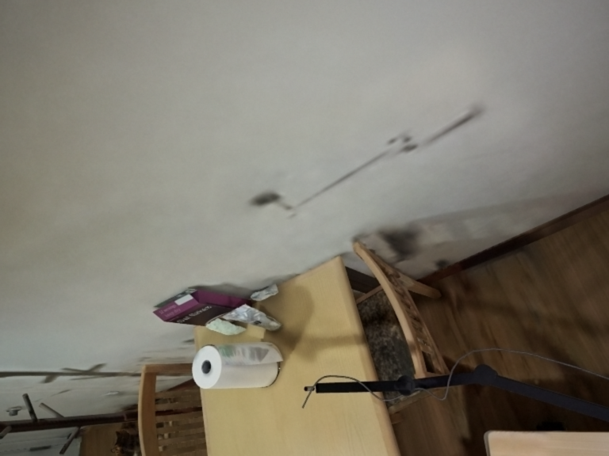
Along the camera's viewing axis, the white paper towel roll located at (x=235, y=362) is 1.40 m out.
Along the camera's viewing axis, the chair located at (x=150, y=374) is 1.84 m out.
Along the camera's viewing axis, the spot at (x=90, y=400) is 2.51 m out.
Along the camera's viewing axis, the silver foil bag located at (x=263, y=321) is 1.58 m out.
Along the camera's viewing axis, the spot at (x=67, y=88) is 0.72 m out.
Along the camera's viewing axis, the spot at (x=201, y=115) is 0.85 m out.
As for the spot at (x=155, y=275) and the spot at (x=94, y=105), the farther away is the spot at (x=155, y=275).
